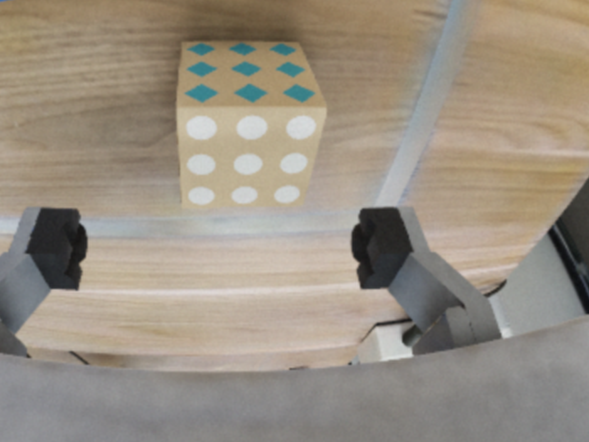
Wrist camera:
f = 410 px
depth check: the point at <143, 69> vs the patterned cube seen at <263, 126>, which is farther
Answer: point at <143, 69>
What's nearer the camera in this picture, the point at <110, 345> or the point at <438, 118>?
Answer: point at <438, 118>
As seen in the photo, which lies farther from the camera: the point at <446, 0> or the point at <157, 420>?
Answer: point at <446, 0>
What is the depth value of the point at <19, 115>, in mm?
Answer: 184
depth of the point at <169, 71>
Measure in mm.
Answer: 184
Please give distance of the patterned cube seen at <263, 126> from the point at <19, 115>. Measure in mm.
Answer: 144
